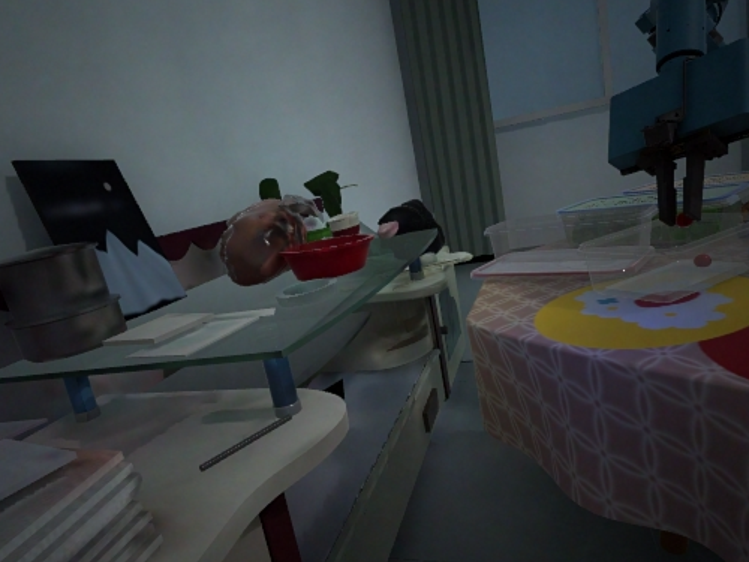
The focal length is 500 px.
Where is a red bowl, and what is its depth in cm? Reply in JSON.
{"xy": [312, 257], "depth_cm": 84.4}
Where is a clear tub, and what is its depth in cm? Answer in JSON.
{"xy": [689, 258], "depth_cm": 45.8}
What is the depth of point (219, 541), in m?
0.44
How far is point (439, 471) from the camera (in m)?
1.20
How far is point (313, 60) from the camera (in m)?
2.03
